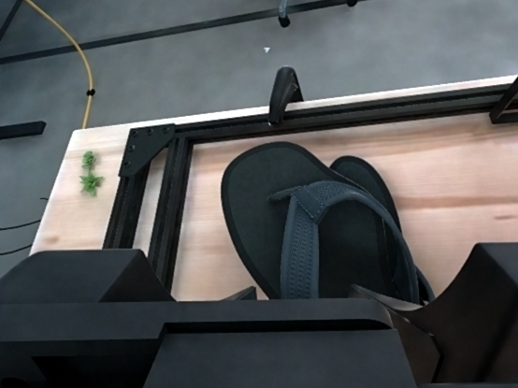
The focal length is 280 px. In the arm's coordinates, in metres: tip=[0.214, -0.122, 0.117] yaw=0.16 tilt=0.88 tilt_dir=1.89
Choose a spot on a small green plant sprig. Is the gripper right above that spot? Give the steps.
Small green plant sprig: at (87, 180)
Going straight down, the gripper lands at: (309, 291)
Offset right in the picture ≈ -0.282 m
Offset up in the picture ≈ 0.124 m
Picture right, in the arm's axes = (cos(yaw), sin(yaw)) = (cos(0.16), sin(0.16)) = (0.987, 0.159)
Picture up, in the arm's axes = (-sin(yaw), cos(yaw)) = (-0.159, 0.987)
Move = offset right × picture right + offset up × picture up = -0.282 × (0.987, 0.159) + 0.124 × (-0.159, 0.987) = (-0.298, 0.078) m
New position = tip + move = (0.214, -0.122) + (-0.298, 0.078) = (-0.084, -0.044) m
Distance to move = √((-0.298)² + 0.078²) = 0.308 m
Lined up (within 0.02 m)? 0.308 ≥ 0.02, so no
